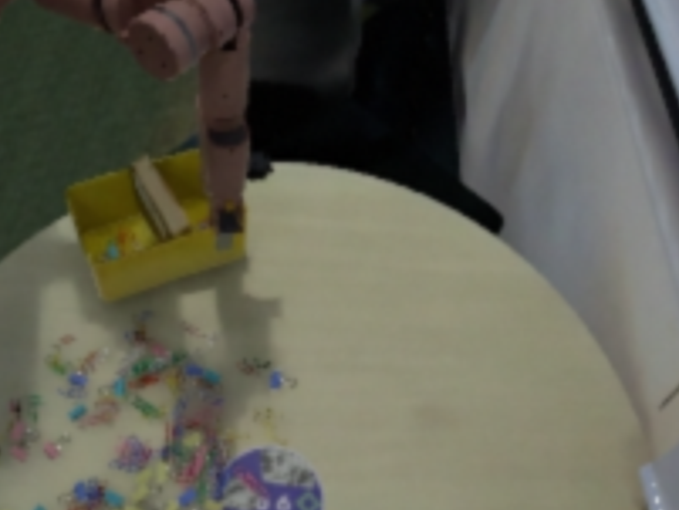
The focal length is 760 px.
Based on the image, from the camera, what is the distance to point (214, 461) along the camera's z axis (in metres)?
0.871

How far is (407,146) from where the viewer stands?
155.0cm

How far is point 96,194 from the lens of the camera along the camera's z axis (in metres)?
0.978

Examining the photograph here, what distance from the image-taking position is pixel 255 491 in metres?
0.861

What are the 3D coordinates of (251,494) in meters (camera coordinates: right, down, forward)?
(-0.105, 0.261, 0.863)

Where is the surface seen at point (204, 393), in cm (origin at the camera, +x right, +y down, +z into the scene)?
(-16.9, 16.0, 91.4)

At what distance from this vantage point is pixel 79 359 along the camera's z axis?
3.034ft

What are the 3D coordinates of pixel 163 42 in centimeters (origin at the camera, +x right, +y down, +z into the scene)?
(-14.1, -16.8, 56.9)

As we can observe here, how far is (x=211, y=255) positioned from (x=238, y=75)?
356 mm

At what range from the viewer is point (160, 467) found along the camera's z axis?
0.861m

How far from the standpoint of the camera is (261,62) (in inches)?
55.22

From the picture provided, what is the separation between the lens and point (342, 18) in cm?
146.2

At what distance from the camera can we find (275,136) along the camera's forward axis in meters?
1.561
